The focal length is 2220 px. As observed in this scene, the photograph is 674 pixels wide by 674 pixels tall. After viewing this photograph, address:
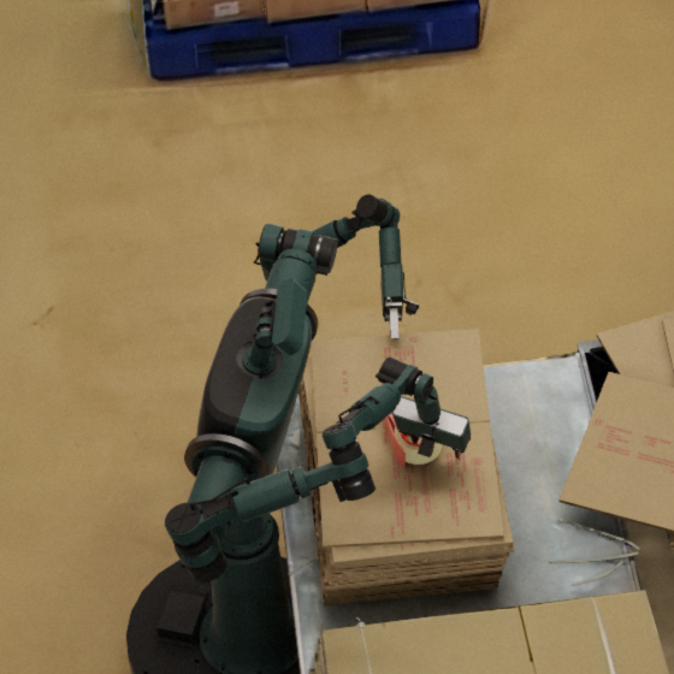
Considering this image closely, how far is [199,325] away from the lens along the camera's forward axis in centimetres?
610.0

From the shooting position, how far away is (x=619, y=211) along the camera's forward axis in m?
6.33

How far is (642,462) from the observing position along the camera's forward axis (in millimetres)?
4728

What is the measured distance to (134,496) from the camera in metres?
5.73

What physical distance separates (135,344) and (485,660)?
6.582ft

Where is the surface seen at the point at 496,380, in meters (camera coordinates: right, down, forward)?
(0.358, 0.099, 4.990)

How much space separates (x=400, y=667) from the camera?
4338 millimetres

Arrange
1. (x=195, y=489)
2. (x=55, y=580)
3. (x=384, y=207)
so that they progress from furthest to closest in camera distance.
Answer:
(x=55, y=580) → (x=384, y=207) → (x=195, y=489)

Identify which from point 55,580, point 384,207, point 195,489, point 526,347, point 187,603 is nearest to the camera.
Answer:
point 195,489

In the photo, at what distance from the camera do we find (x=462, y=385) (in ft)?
15.48

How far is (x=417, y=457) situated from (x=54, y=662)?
1316 mm

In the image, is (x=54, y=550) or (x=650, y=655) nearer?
(x=650, y=655)

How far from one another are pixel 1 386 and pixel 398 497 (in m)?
1.78

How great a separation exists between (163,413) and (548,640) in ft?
5.93

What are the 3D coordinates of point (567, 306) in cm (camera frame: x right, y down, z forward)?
(63.2, -8.4, 610.2)

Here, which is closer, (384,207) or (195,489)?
(195,489)

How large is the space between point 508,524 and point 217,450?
2.144 feet

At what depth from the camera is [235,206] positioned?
6388 millimetres

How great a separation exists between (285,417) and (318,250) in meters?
0.47

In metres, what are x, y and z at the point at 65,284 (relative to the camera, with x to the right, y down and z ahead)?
(-0.757, -0.146, 6.213)

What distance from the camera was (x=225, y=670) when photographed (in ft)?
16.61

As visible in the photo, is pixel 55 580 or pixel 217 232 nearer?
pixel 55 580

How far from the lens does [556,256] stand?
622.1cm
